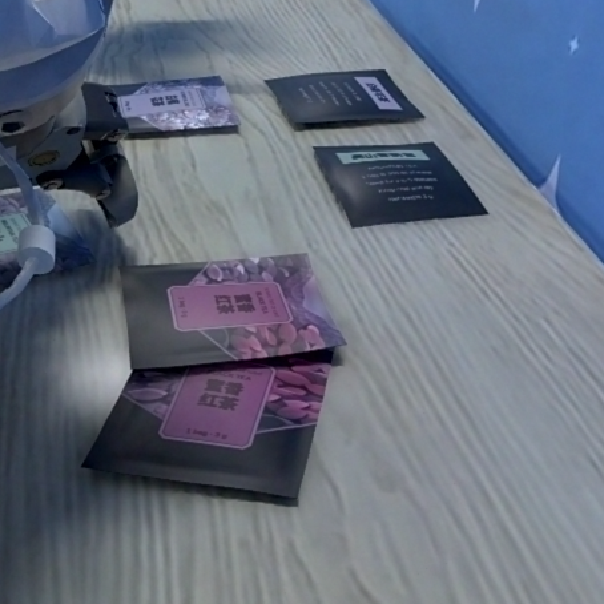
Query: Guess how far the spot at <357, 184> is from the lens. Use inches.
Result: 20.6
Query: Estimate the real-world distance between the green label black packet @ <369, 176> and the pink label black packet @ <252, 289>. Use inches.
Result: 5.2
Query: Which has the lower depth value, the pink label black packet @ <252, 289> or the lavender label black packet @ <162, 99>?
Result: pink label black packet
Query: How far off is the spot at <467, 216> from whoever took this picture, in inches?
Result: 20.0
